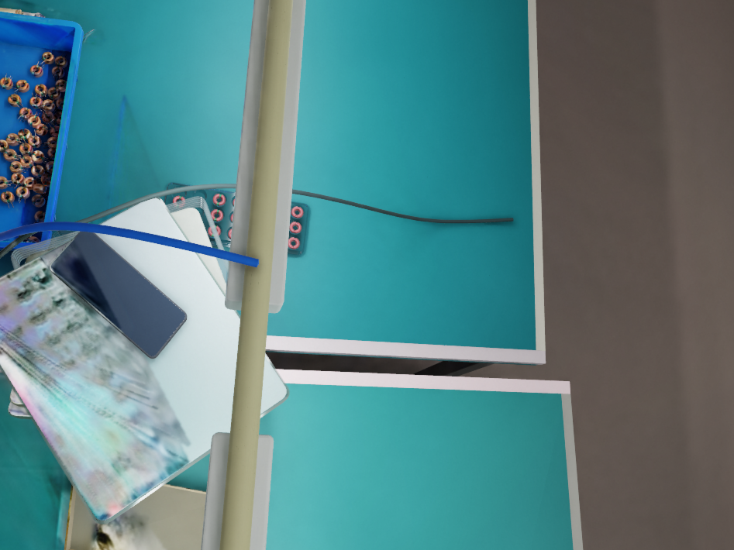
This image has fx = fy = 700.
[request] Does the blue air hose at pixel [98, 228] lie beyond 1.2 feet of the camera? Yes or no?
[reply] Yes.
[request] camera to the dark grey cable at pixel [391, 213] distance pls
[reply] Approximately 4.4 feet.
[request] Estimate depth: the point at [473, 307].
[reply] Estimated at 4.6 feet.
[request] The point at [519, 106] — depth?
[reply] The point at [519, 106] sits about 5.0 feet away.
[request] Give me the range from the camera to the dark smartphone at pixel [73, 266].
[reply] Depth: 3.2 feet.
